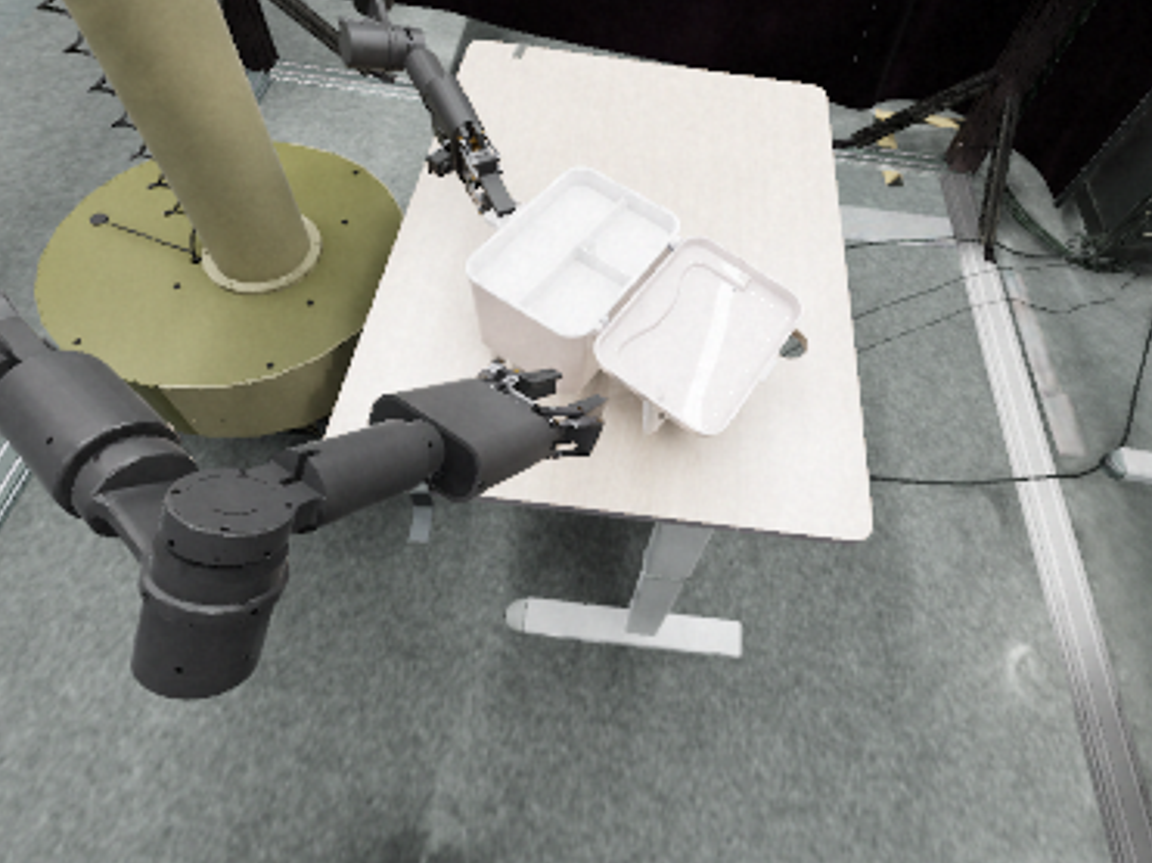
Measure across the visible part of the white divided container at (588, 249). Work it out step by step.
Real size ≈ 15.4 cm
Edges: (526, 205), (623, 293)
Apparent size = √((623 - 526)² + (293 - 205)²) = 131 px
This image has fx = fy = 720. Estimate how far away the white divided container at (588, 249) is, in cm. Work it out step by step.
Depth = focal length × real size / apparent size = 720 × 15.4 / 131 = 84.6 cm
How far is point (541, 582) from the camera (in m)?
1.32
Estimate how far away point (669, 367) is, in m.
0.75
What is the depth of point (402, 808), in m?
1.11
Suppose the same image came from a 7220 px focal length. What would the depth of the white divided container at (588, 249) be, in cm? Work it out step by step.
Depth = focal length × real size / apparent size = 7220 × 15.4 / 131 = 848.8 cm
